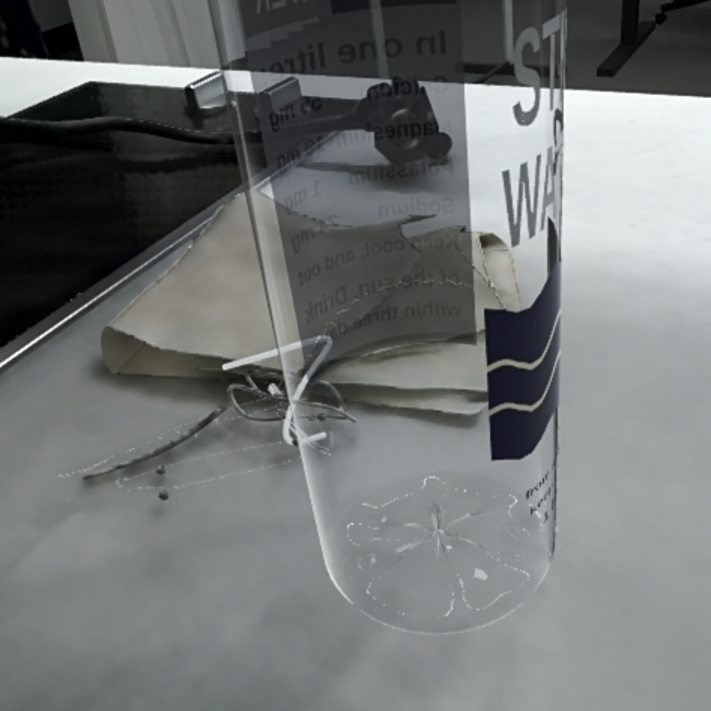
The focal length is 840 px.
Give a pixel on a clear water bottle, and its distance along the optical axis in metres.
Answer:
(366, 223), 0.164 metres

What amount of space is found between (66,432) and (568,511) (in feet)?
0.665

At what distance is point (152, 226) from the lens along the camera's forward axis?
1.635 feet

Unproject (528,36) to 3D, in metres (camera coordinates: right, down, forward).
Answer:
(0.032, -0.059, 0.152)

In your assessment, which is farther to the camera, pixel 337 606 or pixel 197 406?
pixel 197 406

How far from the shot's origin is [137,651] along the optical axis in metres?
0.255

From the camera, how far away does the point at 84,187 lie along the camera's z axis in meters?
0.563

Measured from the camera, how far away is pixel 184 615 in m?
0.264

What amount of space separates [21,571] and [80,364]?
0.125 meters

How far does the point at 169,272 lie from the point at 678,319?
0.239 metres

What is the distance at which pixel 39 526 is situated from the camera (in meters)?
0.305

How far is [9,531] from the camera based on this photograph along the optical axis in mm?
305

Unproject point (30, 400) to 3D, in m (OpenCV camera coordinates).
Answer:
(-0.140, 0.019, 0.372)

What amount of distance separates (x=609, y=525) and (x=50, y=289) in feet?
1.020

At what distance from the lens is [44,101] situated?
29.39 inches

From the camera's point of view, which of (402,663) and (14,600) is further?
(14,600)

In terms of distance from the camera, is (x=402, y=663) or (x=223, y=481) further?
(x=223, y=481)

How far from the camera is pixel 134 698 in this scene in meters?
0.242
